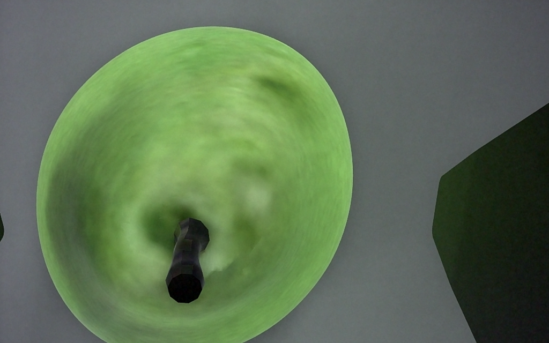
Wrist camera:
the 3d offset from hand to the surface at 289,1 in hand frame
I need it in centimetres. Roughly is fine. right 1 cm; up 1 cm; forward 9 cm
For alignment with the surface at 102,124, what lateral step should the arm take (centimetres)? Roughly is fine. left 2 cm
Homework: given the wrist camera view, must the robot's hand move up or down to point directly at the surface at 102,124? up
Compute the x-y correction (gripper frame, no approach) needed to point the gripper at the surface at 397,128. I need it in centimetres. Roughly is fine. right 4 cm; down 2 cm
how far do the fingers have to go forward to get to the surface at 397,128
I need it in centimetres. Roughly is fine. approx. 7 cm
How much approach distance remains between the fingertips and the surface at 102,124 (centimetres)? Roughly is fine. approx. 1 cm
